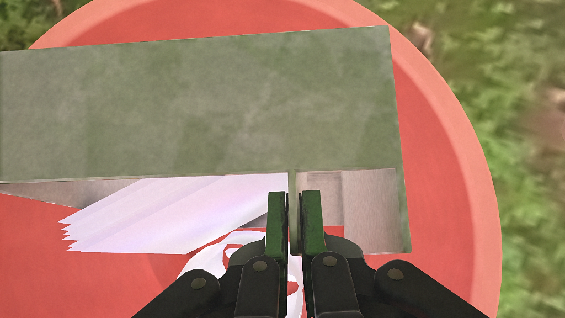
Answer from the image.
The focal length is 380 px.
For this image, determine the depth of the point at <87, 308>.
That's 26.3 centimetres.
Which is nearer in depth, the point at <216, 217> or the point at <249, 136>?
Closer: the point at <249, 136>
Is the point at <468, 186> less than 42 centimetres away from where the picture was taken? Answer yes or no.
yes
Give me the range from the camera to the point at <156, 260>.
That's 36.5 centimetres.
